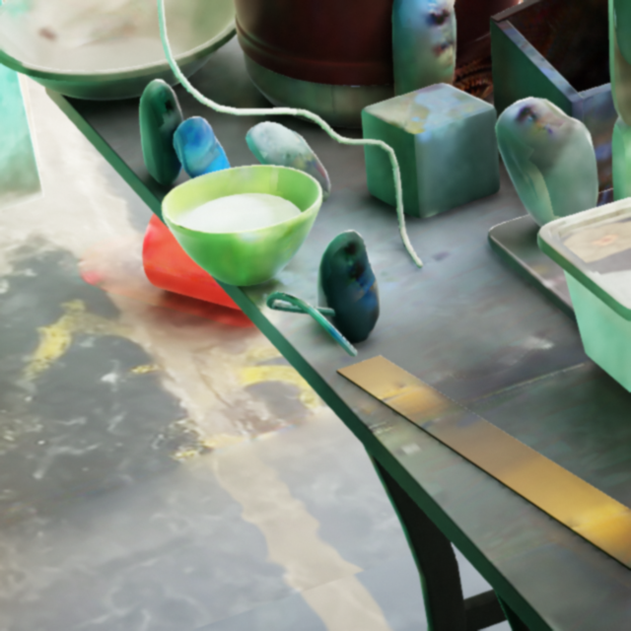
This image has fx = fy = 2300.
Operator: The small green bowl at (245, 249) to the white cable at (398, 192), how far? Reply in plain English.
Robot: A string stretched from the small green bowl at (245, 249) to the white cable at (398, 192) would measure 0.11 m.
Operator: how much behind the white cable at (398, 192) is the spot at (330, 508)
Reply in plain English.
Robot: Relative to the camera, the spot at (330, 508) is deeper than the white cable at (398, 192) by 1.11 m.
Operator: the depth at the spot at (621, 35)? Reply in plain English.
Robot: In camera coordinates, the spot at (621, 35) has a depth of 1.22 m.
